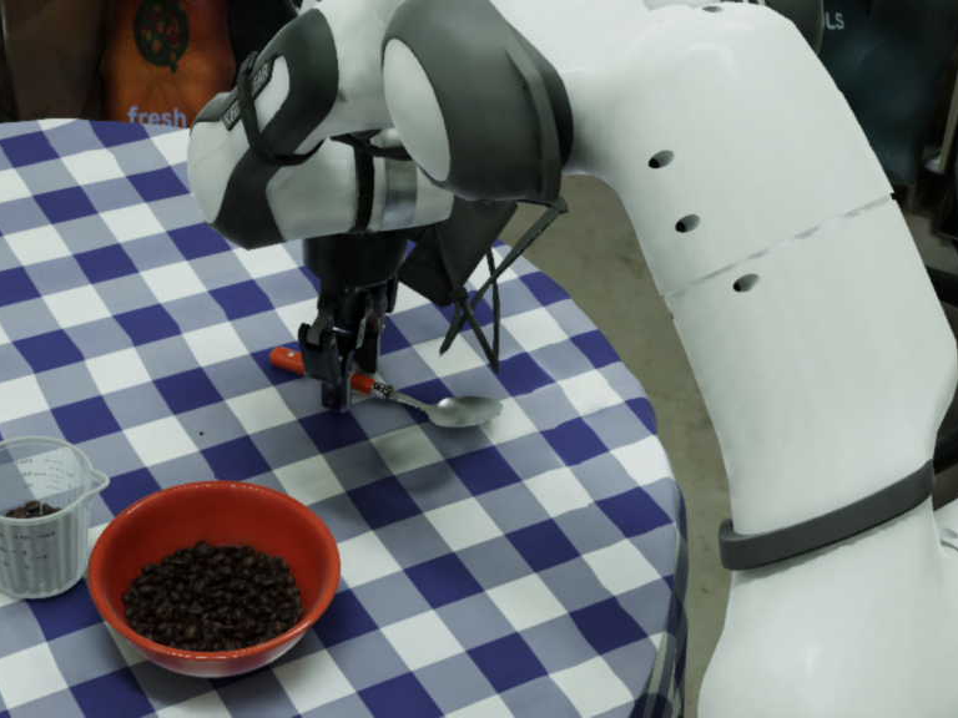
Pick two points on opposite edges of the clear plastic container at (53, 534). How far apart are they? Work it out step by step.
True size ~ 10.6 cm
Endpoints: (53, 437), (53, 595)
Apparent size = 595 - 437 = 158 px
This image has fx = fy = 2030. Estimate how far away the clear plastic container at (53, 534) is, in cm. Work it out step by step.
Depth = focal length * true size / apparent size = 2030 * 10.6 / 158 = 136.2 cm
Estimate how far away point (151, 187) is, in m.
1.734
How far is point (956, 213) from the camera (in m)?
2.987
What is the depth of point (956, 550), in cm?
87.0
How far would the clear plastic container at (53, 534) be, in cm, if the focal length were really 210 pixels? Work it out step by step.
Depth = focal length * true size / apparent size = 210 * 10.6 / 158 = 14.1 cm
